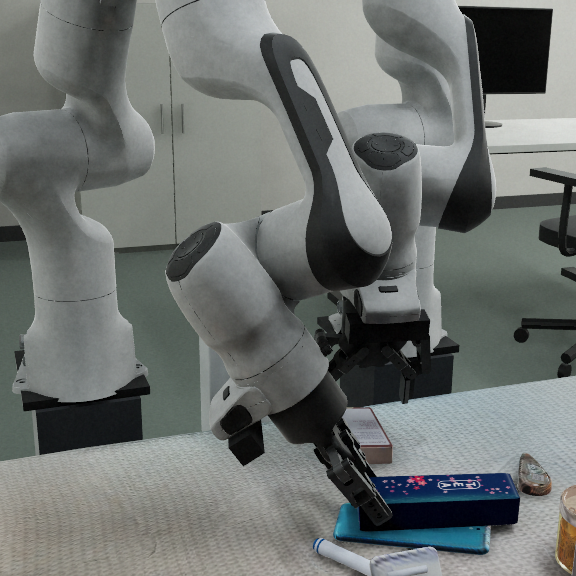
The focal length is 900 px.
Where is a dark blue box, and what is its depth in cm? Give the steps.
Pixel: (433, 491)
Edges: (386, 503), (519, 497)
Size in pixels = sqrt((519 - 386)^2 + (503 - 497)^2) = 133 px
Actual size: about 14.2 cm
Distance from the camera = focal length * actual size / size in pixels = 900 * 14.2 / 133 = 96.1 cm
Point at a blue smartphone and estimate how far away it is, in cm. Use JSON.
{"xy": [479, 543], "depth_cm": 91.8}
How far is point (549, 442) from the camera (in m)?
1.157
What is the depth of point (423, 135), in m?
1.332
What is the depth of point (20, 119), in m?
1.115
